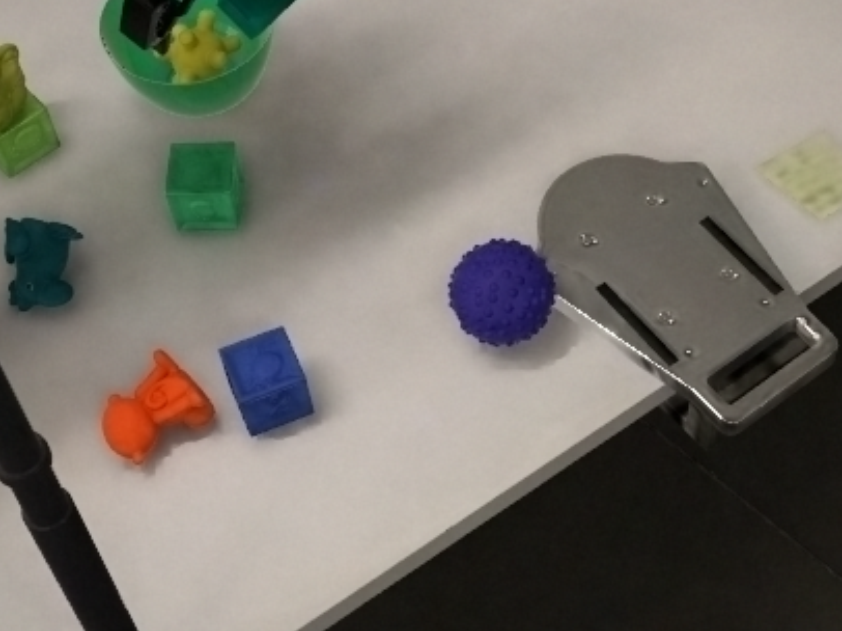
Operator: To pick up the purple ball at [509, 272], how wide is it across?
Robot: 0.08 metres
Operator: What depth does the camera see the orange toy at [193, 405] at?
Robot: 1.37 metres
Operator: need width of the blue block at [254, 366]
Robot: 0.06 metres
